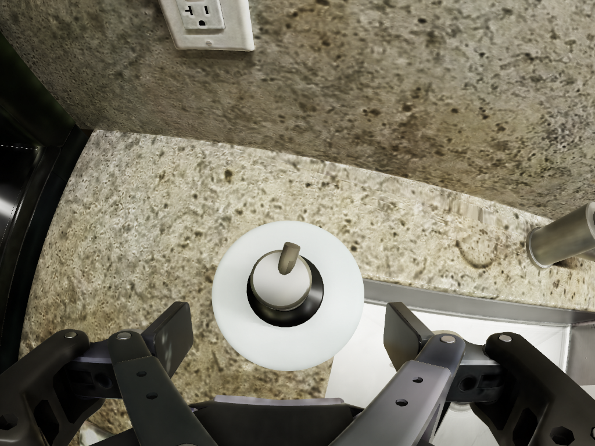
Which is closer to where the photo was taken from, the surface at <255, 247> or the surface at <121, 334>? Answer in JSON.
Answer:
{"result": "surface at <121, 334>"}
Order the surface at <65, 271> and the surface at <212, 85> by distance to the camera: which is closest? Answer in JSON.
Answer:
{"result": "surface at <212, 85>"}
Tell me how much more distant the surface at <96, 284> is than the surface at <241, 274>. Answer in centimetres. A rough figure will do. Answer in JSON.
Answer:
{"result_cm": 17}
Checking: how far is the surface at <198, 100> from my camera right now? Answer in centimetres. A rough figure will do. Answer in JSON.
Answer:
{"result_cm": 27}
